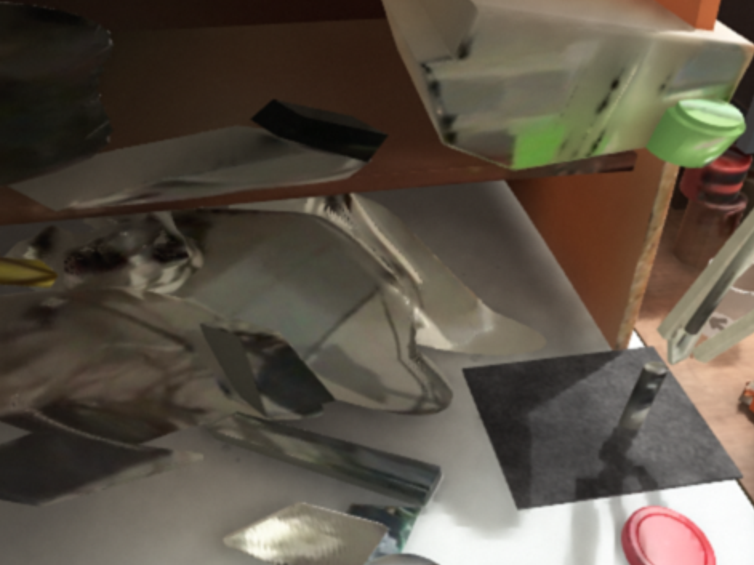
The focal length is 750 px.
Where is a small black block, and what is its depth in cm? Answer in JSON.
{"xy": [346, 132], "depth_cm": 55.1}
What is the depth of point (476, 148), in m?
0.561
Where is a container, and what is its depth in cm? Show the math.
Pixel: (540, 84)
Edge pixels: (393, 38), (731, 98)
Size in pixels = √((731 - 393)² + (98 - 38)²) = 343 px
True size ≈ 26.3 cm
Distance from the camera = focal length · true size / size in pixels = 750 · 26.3 / 343 = 57.5 cm
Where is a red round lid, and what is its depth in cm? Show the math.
Pixel: (674, 536)
Edge pixels: (622, 547), (711, 547)
Size in pixels = 711 - 622 = 89 px
True size ≈ 6.6 cm
Distance from the camera = focal length · true size / size in pixels = 750 · 6.6 / 89 = 55.6 cm
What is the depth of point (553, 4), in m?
0.541
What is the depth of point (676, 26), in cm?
56.0
